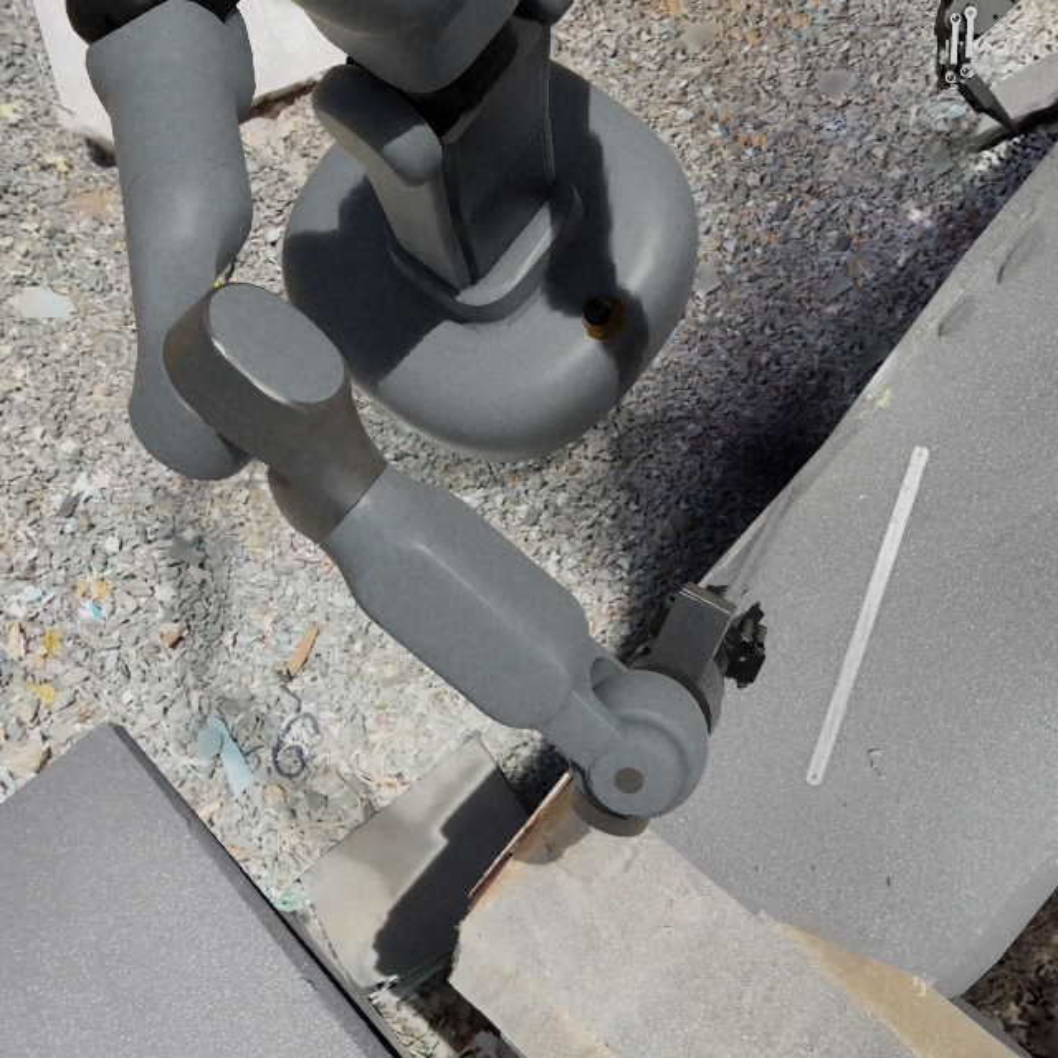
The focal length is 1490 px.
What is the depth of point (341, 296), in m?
2.14
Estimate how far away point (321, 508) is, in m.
0.92
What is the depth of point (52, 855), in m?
1.58
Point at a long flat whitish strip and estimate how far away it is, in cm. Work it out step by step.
Location: (857, 637)
Endpoints: (811, 785), (923, 446)
Size in the image = √((923 − 811)² + (785 − 446)²) = 357 px
Actual size ≈ 30.7 cm
Depth = focal length × actual size ÷ size in the image = 1490 × 30.7 ÷ 357 = 128.1 cm
